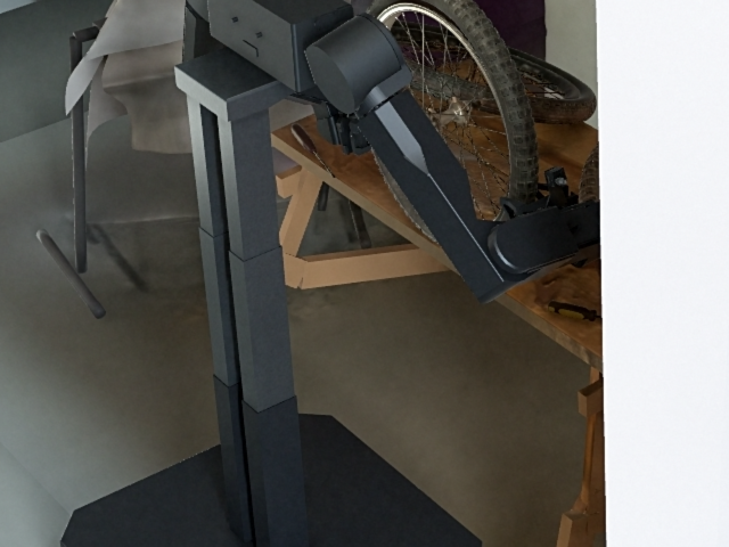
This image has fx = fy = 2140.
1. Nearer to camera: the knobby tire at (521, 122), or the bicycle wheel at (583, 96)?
the knobby tire
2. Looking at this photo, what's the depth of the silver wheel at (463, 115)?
11.9 ft
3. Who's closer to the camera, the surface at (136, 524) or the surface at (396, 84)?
the surface at (396, 84)
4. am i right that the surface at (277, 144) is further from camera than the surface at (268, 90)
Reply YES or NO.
YES
